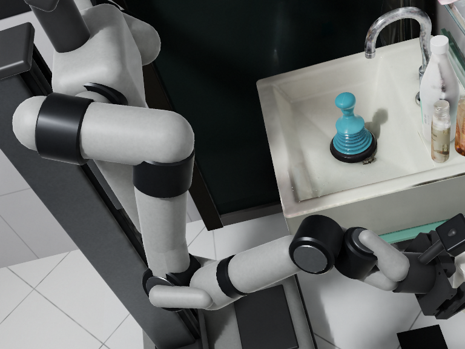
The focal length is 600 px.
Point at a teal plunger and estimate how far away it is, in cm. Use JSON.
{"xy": [353, 151], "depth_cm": 124.2}
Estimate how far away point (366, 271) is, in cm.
81.2
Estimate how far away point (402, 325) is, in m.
1.758
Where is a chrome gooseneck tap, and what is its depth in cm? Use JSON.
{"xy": [373, 28], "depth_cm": 106.7}
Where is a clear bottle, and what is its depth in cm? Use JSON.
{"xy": [437, 125], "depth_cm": 103.1}
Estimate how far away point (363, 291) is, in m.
1.859
